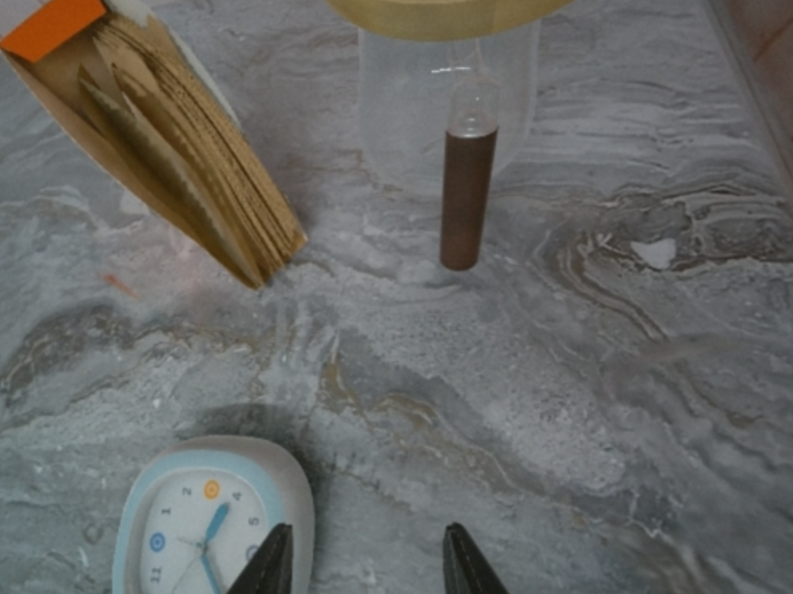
- How far do I shift left or right to line up with the brown paper filters near 172,135? (Unit: millimeters)
- 103 millimetres left
- How far do I shift left or right to line up with the brown coffee filters near 142,146? (Unit: millimeters)
- 129 millimetres left
- How far do I shift left or right to line up with point 785,381? (Unit: millimeters)
- 198 millimetres right
- How far do I shift left or right to line up with point 416,262? (Unit: millimeters)
- 29 millimetres right
- Depth of point 785,381 from the viewer? (Unit: millimeters)
- 161 millimetres
